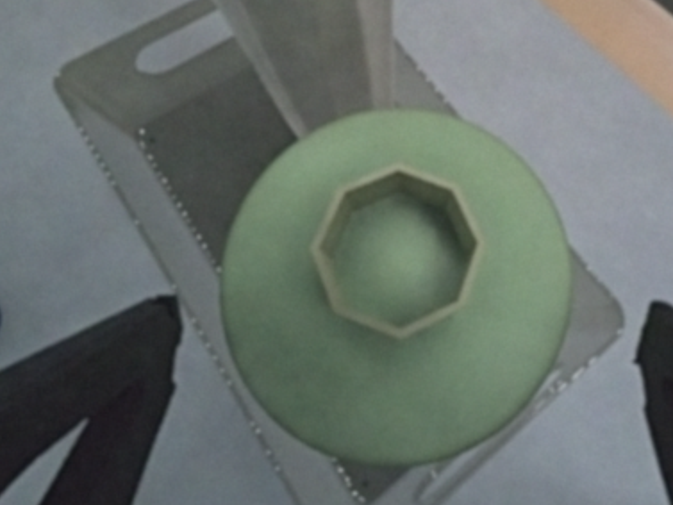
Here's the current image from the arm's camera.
* **nearer of the spot at 22,380 and the spot at 493,289:** The spot at 22,380
* **nearer of the spot at 343,236 and the spot at 209,461:** The spot at 343,236
* **viewer distance to the spot at 320,175:** 11.1 cm
* **the green bottle near 432,339 depth (from camera):** 9.9 cm
* **lens-to-spot at 440,339 distance:** 9.9 cm
* **estimated depth of the spot at 361,423:** 10.3 cm
* **true distance the spot at 22,380 to the green bottle near 432,339:** 6.2 cm
